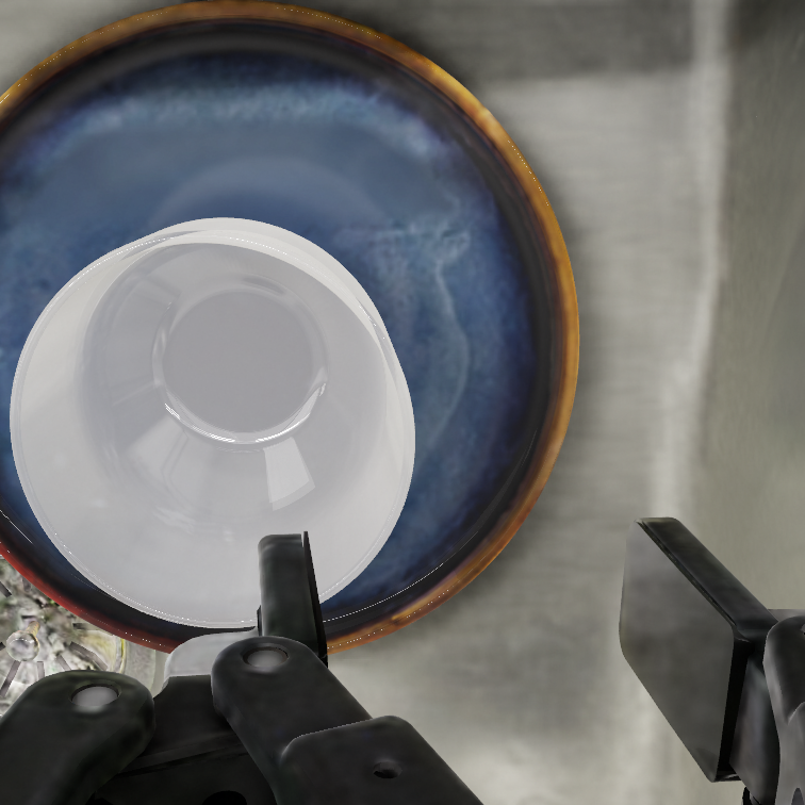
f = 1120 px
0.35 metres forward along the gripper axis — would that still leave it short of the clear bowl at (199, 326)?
no
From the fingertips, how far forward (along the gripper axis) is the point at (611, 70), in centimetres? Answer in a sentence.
Looking down the gripper's axis, the fingertips are behind the point at (611, 70) by 22.1 centimetres.
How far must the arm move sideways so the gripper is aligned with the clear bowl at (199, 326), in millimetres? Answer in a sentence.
Taken left-right from the claw, the clear bowl at (199, 326) is located 46 millimetres to the left.
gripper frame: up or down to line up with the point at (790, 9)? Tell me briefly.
It's up in the gripper's frame.
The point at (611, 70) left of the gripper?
no
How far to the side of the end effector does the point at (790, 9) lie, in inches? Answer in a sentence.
I need to move sideways to line up with the point at (790, 9), and the move is 4.7 inches to the right.
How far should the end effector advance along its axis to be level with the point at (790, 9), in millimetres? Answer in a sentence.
Depth-wise, along the approach, the point at (790, 9) lies in front of the fingers by 182 millimetres.
